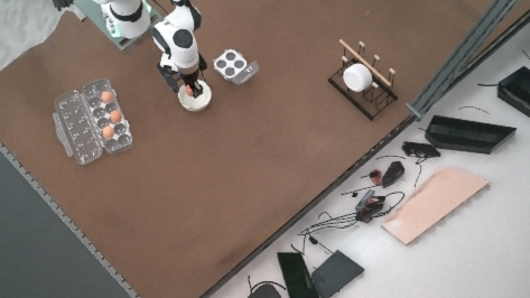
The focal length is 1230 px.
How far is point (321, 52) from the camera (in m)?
4.545
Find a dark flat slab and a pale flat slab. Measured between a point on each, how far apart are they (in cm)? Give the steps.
Dark flat slab: at (332, 276), depth ≈ 425.8 cm
Pale flat slab: at (446, 182), depth ≈ 436.2 cm
Difference across the image ≈ 52.7 cm
Depth difference = 436.2 - 425.8 = 10.4 cm
Distance = sqrt(difference across the image^2 + depth difference^2) = sqrt(52.7^2 + 10.4^2) = 53.7 cm
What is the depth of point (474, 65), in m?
4.460
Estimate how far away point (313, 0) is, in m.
4.644
